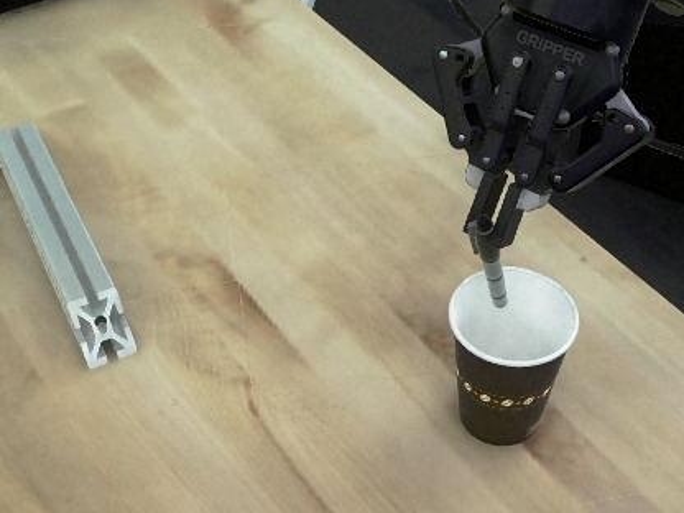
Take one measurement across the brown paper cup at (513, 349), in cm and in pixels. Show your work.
Physical span ≈ 12.9 cm
Endpoints: (513, 266), (513, 445)
Apparent span = 445 - 266 = 179 px
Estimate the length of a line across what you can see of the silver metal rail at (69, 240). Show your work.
Physical span ≈ 4.2 cm
Endpoints: (39, 253), (88, 232)
Apparent span = √((88 - 39)² + (253 - 232)²) = 53 px
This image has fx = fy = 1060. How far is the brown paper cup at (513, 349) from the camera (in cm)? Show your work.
Depth = focal length × physical span / apparent span = 1060 × 12.9 / 179 = 76.4 cm
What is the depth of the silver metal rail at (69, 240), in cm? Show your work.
Depth = focal length × physical span / apparent span = 1060 × 4.2 / 53 = 84.0 cm
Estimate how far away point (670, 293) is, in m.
2.10
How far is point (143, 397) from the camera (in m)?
0.78
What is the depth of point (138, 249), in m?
0.89
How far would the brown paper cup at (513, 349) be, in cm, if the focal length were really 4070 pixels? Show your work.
Depth = focal length × physical span / apparent span = 4070 × 12.9 / 179 = 293.3 cm
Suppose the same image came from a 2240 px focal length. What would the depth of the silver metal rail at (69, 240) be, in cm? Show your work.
Depth = focal length × physical span / apparent span = 2240 × 4.2 / 53 = 177.5 cm
